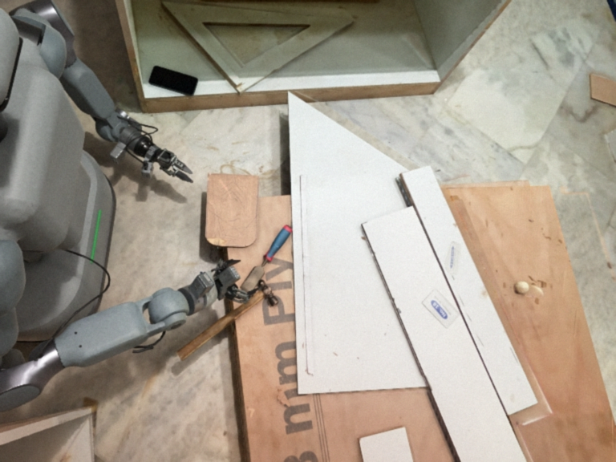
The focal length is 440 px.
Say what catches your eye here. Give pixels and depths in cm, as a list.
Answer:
- black phone [186, 88]: 158.1 cm
- wooden board [226, 228]: 142.0 cm
- white narrow board [439, 220]: 155.0 cm
- chisel [250, 281]: 139.1 cm
- large white sheet [347, 354]: 138.2 cm
- hammer [237, 314]: 133.6 cm

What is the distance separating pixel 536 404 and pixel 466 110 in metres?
1.242

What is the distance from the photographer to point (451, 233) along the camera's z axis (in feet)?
5.069

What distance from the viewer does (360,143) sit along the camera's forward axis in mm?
1624

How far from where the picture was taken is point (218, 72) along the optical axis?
1644 millimetres

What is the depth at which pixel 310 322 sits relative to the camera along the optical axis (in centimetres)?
138.5

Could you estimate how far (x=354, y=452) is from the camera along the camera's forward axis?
1.312 meters

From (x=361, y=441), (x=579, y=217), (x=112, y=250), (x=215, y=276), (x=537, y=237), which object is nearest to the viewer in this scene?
(x=215, y=276)

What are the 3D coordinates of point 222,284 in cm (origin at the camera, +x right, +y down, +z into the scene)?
(-22.9, 14.3, 117.5)

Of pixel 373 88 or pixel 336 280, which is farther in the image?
pixel 373 88

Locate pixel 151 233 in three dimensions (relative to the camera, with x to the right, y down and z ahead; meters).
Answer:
(-0.540, 0.010, 1.508)

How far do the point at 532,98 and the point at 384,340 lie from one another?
145.7 centimetres

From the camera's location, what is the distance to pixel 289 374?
1.339 m

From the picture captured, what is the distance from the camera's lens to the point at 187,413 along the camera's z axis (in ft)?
4.485

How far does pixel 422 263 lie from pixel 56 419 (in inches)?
44.50

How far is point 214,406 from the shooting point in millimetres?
1390

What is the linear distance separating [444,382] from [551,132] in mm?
1354

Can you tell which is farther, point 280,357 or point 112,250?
point 112,250
